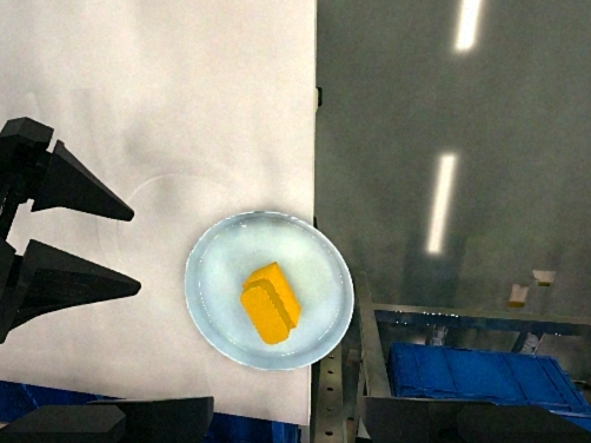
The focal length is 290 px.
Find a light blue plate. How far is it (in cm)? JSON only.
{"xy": [305, 259], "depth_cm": 30.8}
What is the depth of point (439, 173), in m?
0.940
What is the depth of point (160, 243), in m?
0.341
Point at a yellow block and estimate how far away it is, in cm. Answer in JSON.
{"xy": [273, 290], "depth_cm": 27.7}
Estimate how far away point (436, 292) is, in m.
1.064
